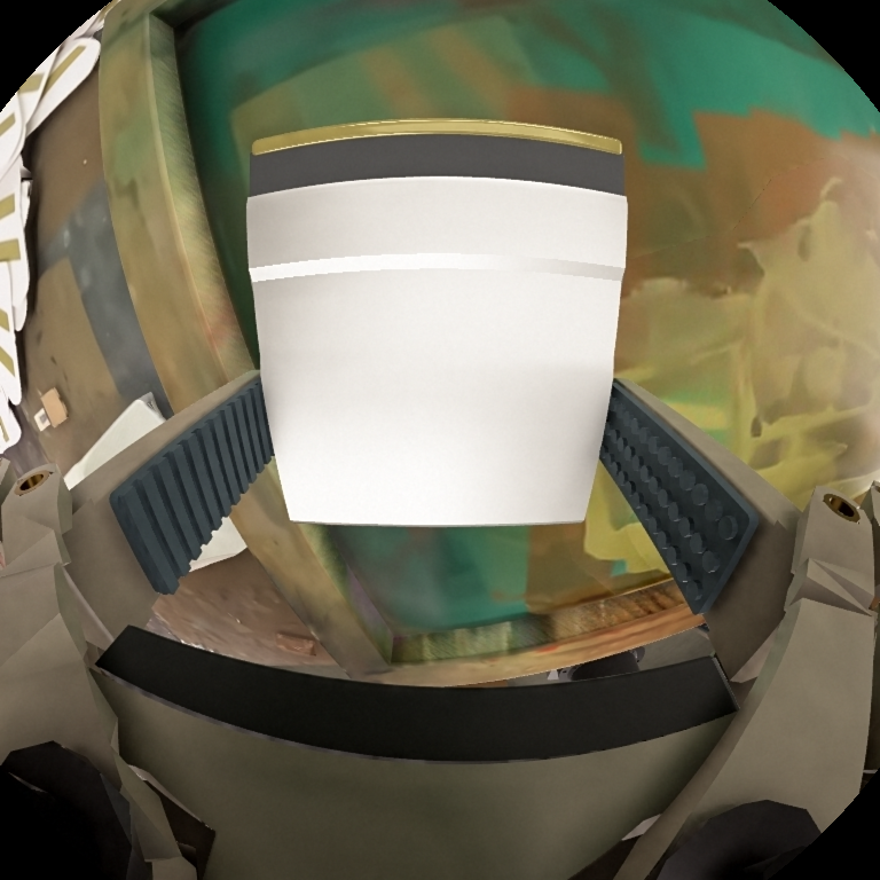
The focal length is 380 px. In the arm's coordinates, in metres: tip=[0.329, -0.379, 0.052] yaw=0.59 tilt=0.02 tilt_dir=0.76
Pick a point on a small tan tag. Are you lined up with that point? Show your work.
Small tan tag: at (52, 399)
Spot straight below the gripper: (440, 354)
Gap right in the picture ≈ -0.251 m
Gap up in the picture ≈ -0.015 m
Picture right, in the arm's axes = (cos(yaw), sin(yaw)) = (cos(0.59), sin(0.59)) = (0.831, 0.556)
Picture up, in the arm's axes = (-sin(yaw), cos(yaw)) = (-0.556, 0.831)
Move = gap right × picture right + gap up × picture up = -0.251 × (0.831, 0.556) + (-0.015) × (-0.556, 0.831) = (-0.200, -0.152) m
Target = tip + move = (0.329, -0.379) + (-0.200, -0.152) = (0.129, -0.531) m
Distance to move = √((-0.200)² + (-0.152)²) = 0.251 m
Lined up (within 0.02 m)? 0.251 ≥ 0.02, so no
